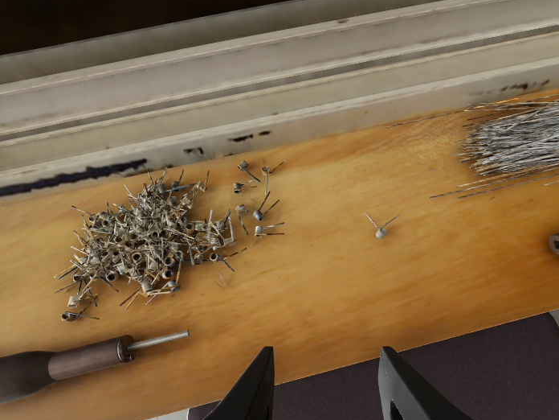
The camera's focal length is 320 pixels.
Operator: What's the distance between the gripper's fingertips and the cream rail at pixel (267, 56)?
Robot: 14.2 cm.
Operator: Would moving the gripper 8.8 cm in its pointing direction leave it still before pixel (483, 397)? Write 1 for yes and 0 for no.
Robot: 1
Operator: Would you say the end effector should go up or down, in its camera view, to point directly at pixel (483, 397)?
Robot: Down.
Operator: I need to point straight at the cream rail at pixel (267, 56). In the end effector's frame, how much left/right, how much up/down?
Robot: 2.6 cm left / 9.7 cm up.
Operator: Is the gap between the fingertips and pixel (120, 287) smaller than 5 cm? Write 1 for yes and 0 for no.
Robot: 0
